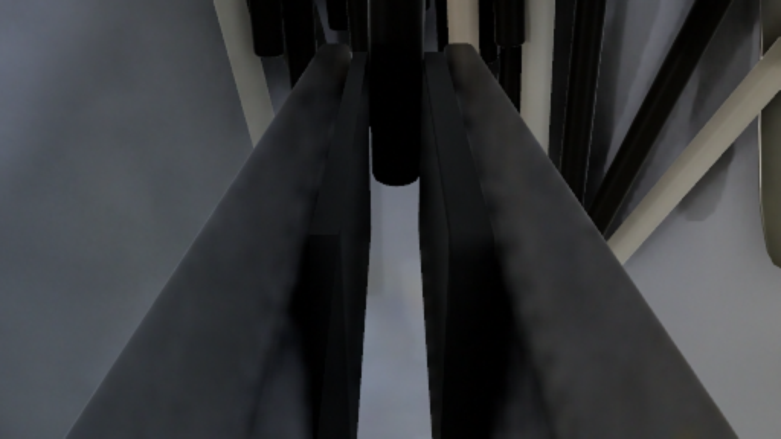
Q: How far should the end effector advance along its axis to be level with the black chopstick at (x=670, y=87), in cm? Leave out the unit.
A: 5.3
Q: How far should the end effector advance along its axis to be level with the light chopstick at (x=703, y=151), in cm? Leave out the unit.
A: 5.1
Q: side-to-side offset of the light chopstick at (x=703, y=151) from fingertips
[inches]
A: right by 2.8
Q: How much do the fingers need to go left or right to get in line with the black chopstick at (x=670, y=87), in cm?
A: right by 6.2
